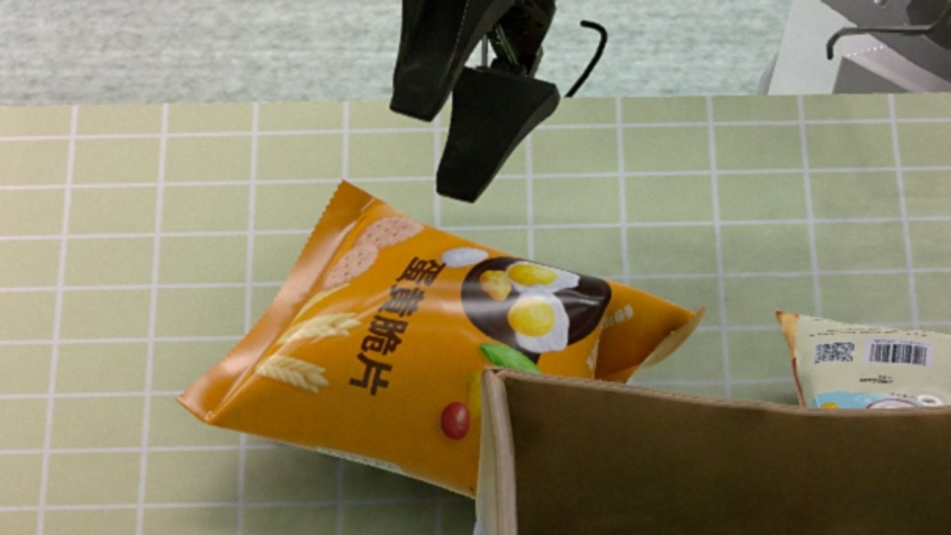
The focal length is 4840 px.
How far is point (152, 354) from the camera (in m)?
2.410
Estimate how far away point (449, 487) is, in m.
2.302
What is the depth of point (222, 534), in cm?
231.4
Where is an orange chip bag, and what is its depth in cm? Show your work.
Location: (412, 323)
Opposite edges: (399, 473), (480, 244)
Apparent size = sqrt((480 - 399)^2 + (473 - 244)^2) = 243 px
Actual size ≈ 11.9 cm
Distance = focal length * actual size / apparent size = 4840 * 11.9 / 243 = 237.0 cm
